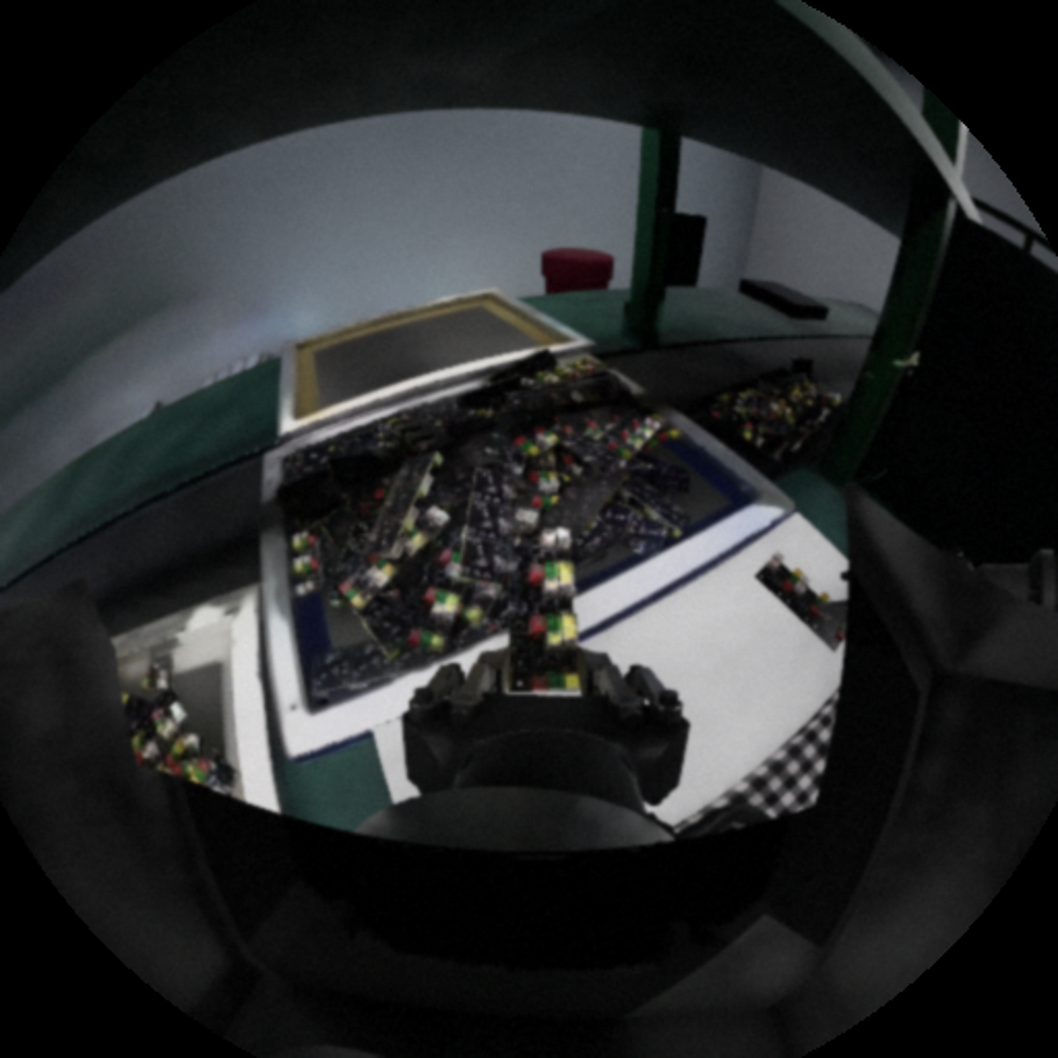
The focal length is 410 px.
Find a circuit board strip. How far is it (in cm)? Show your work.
Position in the image: (536, 602)
Edge pixels: (508, 610), (573, 610)
Size in the image = 573 - 508 = 65 px
Actual size: about 4.0 cm
Depth = focal length * actual size / size in the image = 410 * 4.0 / 65 = 25.2 cm
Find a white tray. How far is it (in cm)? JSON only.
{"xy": [203, 631], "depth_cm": 28.8}
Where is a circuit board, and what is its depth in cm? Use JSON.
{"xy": [360, 573], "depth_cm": 31.6}
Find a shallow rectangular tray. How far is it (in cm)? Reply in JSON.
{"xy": [372, 364], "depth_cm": 63.9}
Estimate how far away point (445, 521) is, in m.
0.33
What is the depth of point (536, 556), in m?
0.26
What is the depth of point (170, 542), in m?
0.39
